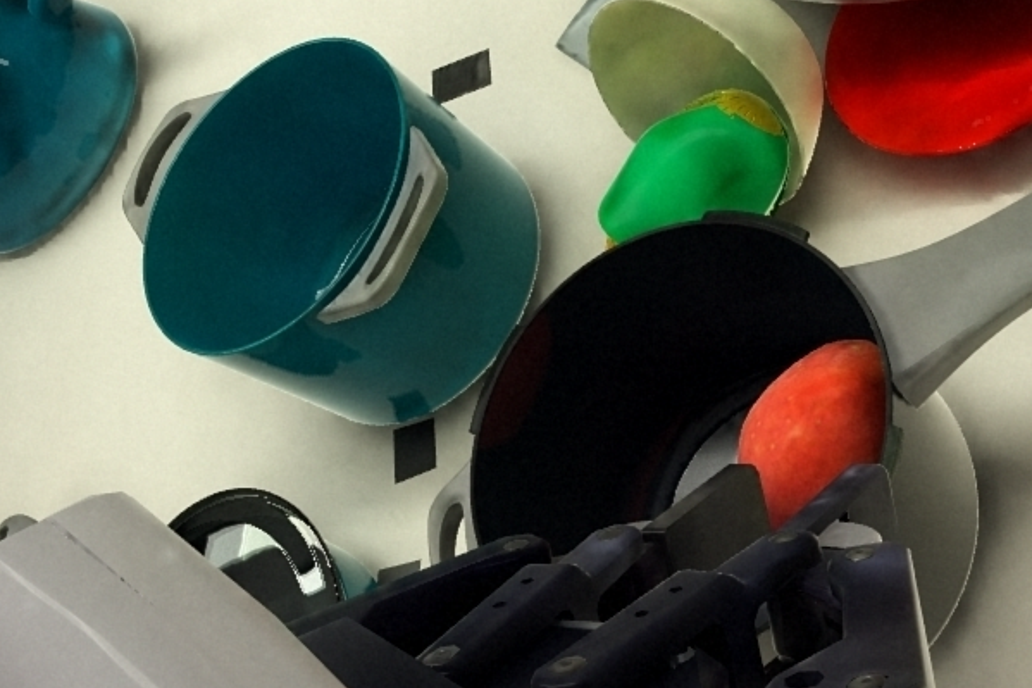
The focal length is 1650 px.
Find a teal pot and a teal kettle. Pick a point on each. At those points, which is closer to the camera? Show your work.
Teal pot: at (428, 233), depth ≈ 51.3 cm
Teal kettle: at (45, 104), depth ≈ 71.6 cm
Compare the depths: 51.3 < 71.6
Closer: teal pot
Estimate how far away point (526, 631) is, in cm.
27.5
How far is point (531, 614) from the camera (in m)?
0.277
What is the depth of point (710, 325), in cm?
46.5
